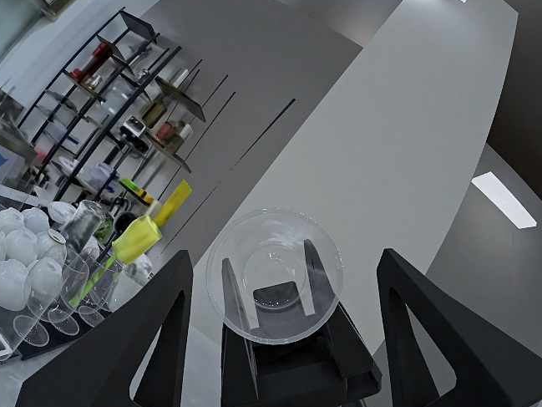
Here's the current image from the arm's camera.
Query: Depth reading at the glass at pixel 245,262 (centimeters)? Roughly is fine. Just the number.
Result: 16
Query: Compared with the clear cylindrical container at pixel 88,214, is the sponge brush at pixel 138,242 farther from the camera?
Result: no
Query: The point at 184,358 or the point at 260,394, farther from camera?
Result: point at 260,394
